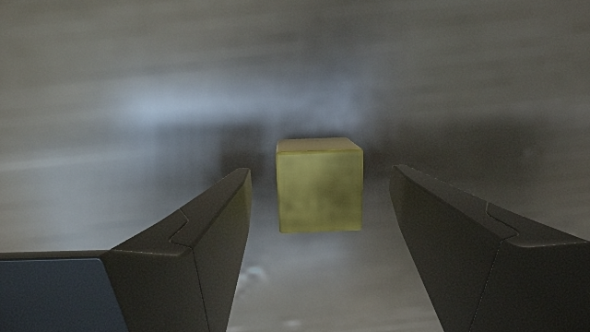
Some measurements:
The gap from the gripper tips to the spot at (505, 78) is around 0.082 m.
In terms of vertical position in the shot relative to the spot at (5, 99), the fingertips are further down.
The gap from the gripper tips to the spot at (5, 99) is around 0.120 m.
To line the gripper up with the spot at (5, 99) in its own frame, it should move 0.115 m left and 0.023 m up.
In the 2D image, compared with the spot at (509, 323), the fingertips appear higher.
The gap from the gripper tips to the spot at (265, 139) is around 0.029 m.
